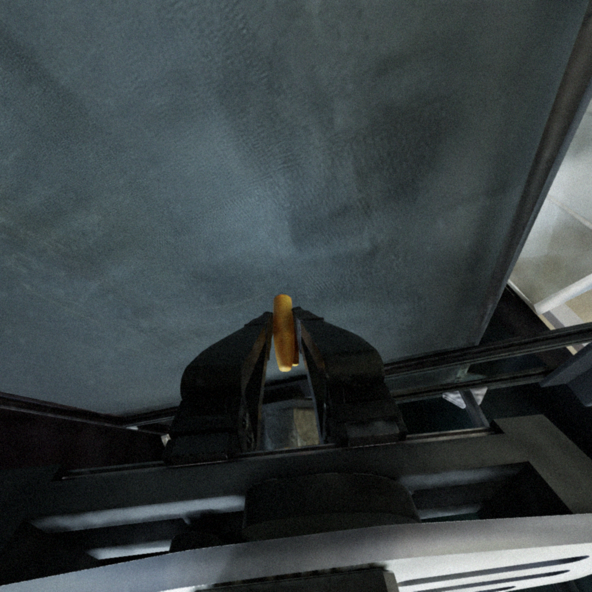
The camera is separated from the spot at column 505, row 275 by 21.9 centimeters.
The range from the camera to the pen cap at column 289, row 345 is 13.1 centimeters.
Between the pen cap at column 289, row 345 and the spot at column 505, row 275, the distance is 23.2 centimeters.
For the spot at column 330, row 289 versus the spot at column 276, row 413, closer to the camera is the spot at column 330, row 289.
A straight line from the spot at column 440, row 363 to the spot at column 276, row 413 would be 27.3 centimeters long.
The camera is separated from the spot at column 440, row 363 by 33.9 centimeters.
